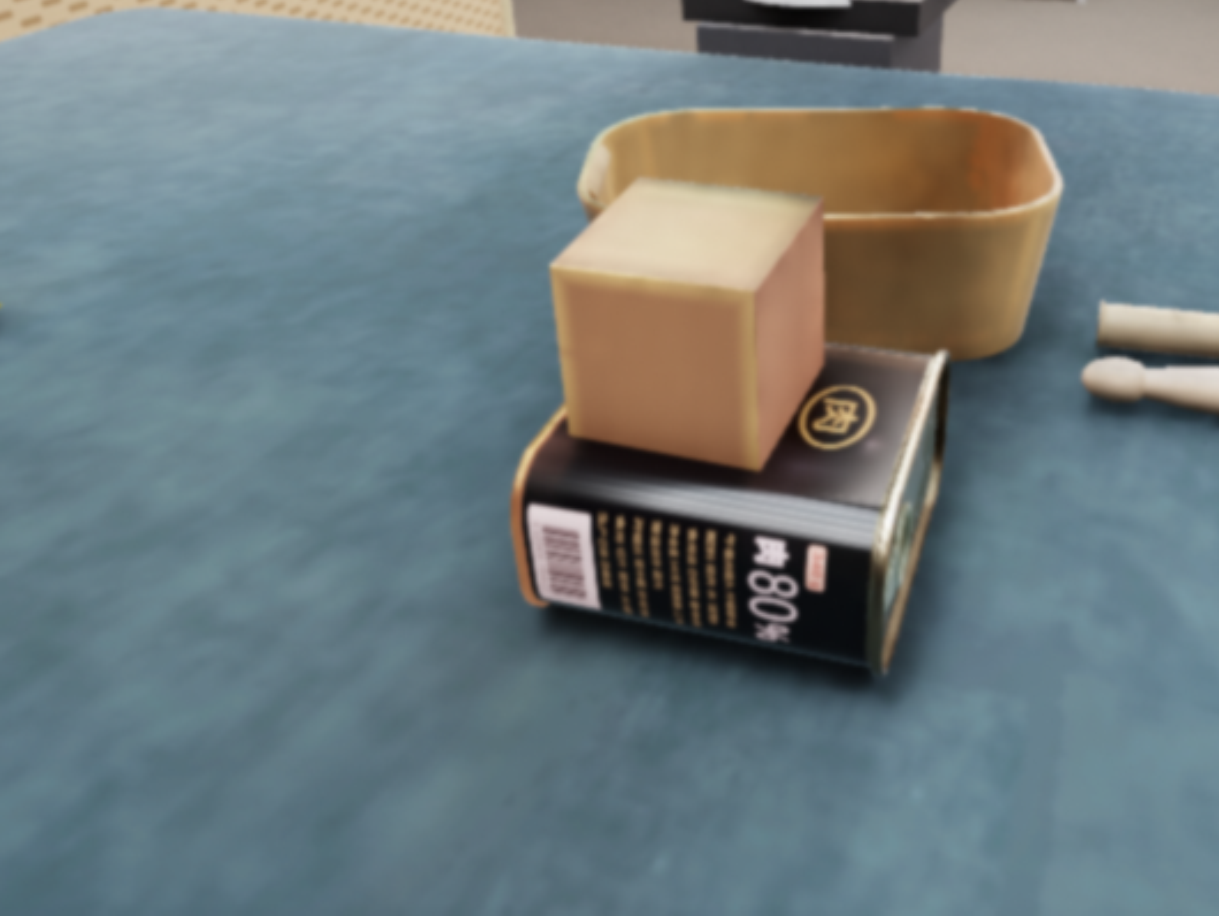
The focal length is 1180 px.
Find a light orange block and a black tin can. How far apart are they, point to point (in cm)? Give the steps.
Light orange block: at (698, 371), depth ≈ 26.7 cm
Black tin can: at (803, 537), depth ≈ 26.2 cm
Offset in the image plane ≈ 4.4 cm
Depth offset = 26.7 - 26.2 = 0.5 cm
Distance = sqrt(offset in the image plane^2 + depth offset^2) = sqrt(4.4^2 + 0.5^2) = 4.4 cm
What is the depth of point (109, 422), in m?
0.396
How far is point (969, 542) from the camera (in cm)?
32.4
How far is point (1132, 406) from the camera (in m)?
0.380
